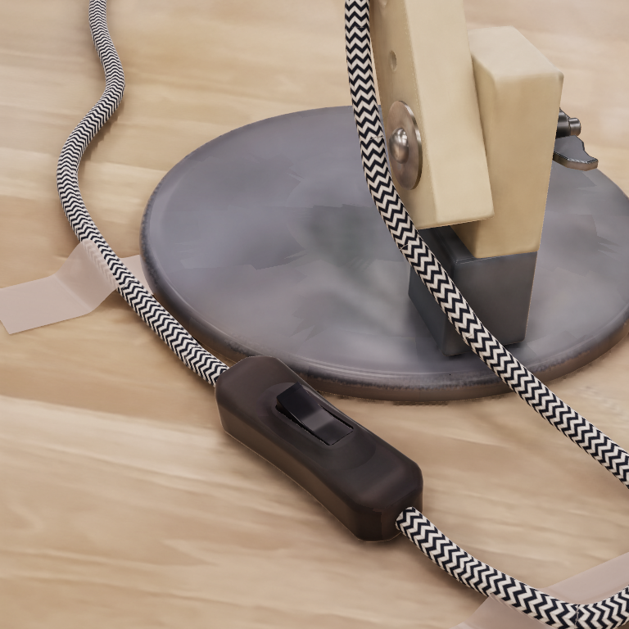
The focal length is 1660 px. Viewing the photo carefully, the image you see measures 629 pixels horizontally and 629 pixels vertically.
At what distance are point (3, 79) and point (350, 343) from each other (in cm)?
19.7

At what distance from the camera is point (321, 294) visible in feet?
1.481

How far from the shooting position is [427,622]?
367 millimetres

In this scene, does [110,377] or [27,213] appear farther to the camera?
[27,213]

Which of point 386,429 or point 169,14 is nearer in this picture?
point 386,429

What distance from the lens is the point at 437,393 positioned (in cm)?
42.7

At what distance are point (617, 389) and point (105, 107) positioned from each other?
200 millimetres

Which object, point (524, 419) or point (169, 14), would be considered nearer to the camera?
point (524, 419)

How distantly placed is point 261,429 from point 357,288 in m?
0.070

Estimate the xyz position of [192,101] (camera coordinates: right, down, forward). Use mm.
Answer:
(-41, -72, 560)

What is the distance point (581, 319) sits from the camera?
1.472 feet

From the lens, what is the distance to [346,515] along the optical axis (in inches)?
15.08

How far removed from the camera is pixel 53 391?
16.89 inches

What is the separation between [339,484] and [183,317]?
88mm

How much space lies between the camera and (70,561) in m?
0.378

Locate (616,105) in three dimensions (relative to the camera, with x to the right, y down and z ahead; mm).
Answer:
(103, -72, 568)

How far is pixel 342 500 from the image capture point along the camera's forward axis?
0.380 m
